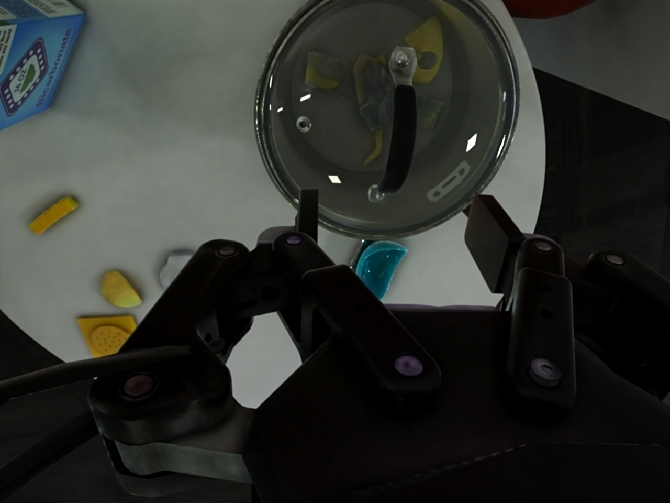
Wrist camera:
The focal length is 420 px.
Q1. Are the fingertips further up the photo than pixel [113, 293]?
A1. Yes

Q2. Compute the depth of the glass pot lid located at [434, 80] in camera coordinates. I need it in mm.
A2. 257

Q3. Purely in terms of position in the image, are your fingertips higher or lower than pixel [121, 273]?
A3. Higher

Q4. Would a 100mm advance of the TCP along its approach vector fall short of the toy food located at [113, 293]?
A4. Yes

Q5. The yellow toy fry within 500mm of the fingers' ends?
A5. Yes

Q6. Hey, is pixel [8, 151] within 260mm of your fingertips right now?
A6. No

